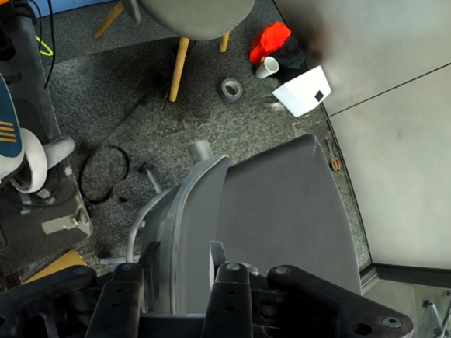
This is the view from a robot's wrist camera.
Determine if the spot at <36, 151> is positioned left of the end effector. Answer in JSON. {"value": true}
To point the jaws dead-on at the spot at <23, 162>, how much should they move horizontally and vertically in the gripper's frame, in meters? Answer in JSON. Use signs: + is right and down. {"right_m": -0.233, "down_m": -0.047}
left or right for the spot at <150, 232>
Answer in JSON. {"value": "left"}
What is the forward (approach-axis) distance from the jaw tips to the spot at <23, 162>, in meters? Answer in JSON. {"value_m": 0.218}
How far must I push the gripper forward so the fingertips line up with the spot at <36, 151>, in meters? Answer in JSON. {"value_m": 0.213}
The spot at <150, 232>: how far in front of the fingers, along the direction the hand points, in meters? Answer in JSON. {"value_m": 0.241}
